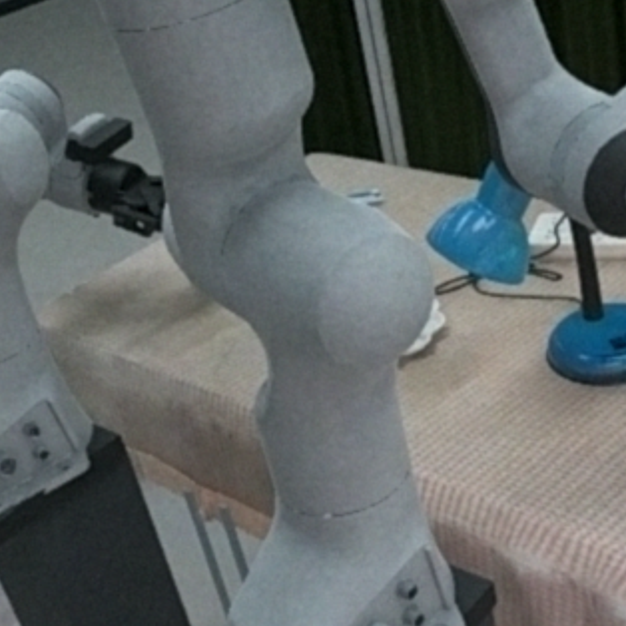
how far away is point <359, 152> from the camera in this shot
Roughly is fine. about 2.1 metres
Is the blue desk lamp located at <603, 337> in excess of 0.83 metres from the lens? yes
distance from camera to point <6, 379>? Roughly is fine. about 1.2 metres
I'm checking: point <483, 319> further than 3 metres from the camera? no
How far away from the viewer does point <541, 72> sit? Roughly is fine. about 0.9 metres
